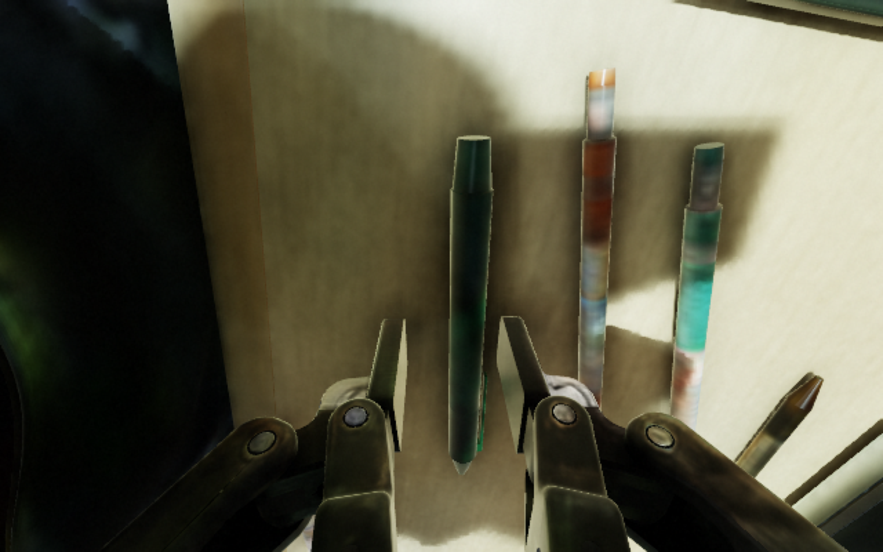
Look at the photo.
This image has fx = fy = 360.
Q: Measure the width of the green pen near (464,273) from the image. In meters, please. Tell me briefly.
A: About 0.011 m.
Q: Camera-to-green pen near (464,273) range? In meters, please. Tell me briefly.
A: Looks like 0.109 m.
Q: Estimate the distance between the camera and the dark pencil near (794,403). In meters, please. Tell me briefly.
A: Maybe 0.139 m.
